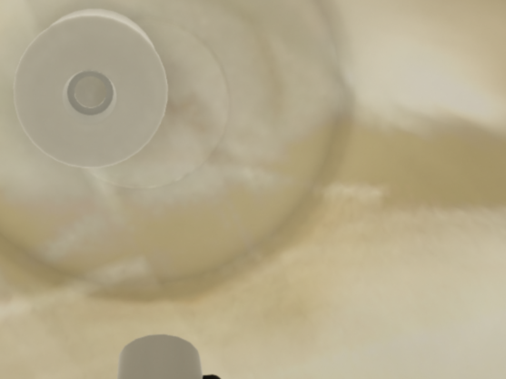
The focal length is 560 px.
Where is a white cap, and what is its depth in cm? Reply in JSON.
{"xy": [56, 55], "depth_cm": 19.0}
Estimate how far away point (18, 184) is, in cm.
25.2
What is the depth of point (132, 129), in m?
0.20
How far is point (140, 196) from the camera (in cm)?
26.1
